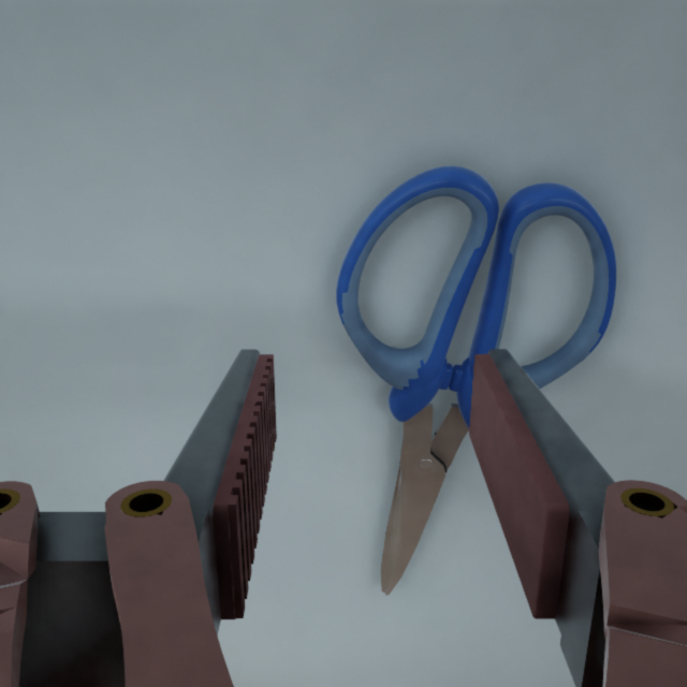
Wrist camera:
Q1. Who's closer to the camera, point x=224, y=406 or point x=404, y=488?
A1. Should be point x=224, y=406.

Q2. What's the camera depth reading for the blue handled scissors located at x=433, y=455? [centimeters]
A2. It's 21.4 centimetres away.

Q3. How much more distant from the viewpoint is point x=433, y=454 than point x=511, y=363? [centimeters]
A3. Something like 7.5 centimetres.

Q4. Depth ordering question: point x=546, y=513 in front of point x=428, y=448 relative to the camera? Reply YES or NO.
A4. YES.

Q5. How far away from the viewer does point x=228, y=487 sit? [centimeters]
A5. Approximately 9.9 centimetres.

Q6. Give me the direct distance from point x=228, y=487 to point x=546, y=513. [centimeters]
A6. Roughly 4.4 centimetres in a straight line.

